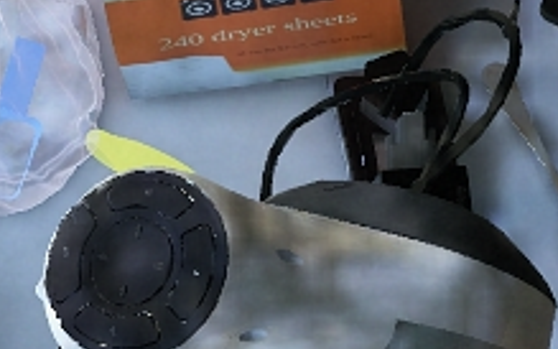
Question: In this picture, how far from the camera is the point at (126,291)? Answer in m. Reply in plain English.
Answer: By my estimate, the point at (126,291) is 0.8 meters from the camera.

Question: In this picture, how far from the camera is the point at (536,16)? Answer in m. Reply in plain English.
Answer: By my estimate, the point at (536,16) is 1.4 meters from the camera.

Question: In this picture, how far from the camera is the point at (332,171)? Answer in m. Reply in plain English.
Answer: By my estimate, the point at (332,171) is 1.4 meters from the camera.

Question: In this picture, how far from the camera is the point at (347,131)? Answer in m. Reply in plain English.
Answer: By my estimate, the point at (347,131) is 1.4 meters from the camera.

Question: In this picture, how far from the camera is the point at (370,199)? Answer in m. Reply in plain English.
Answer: By my estimate, the point at (370,199) is 0.8 meters from the camera.

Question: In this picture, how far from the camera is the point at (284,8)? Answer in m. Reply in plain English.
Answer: By my estimate, the point at (284,8) is 1.3 meters from the camera.

